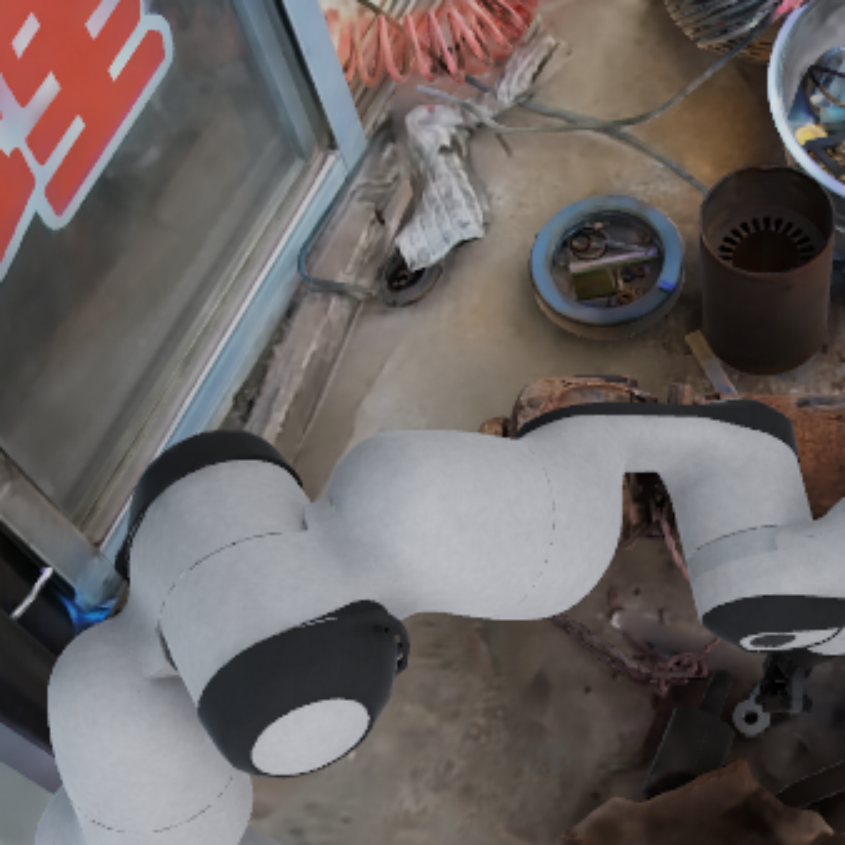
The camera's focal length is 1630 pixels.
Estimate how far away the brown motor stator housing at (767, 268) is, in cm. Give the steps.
Actual span ≈ 22.1 cm
Edge pixels: (767, 163), (767, 374)
Span in pixels = 374 − 163 = 211 px
Distance = focal length × actual span / span in pixels = 1630 × 22.1 / 211 = 170.7 cm
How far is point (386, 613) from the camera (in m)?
0.894
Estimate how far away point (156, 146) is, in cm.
160.4
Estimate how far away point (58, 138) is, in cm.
145.9
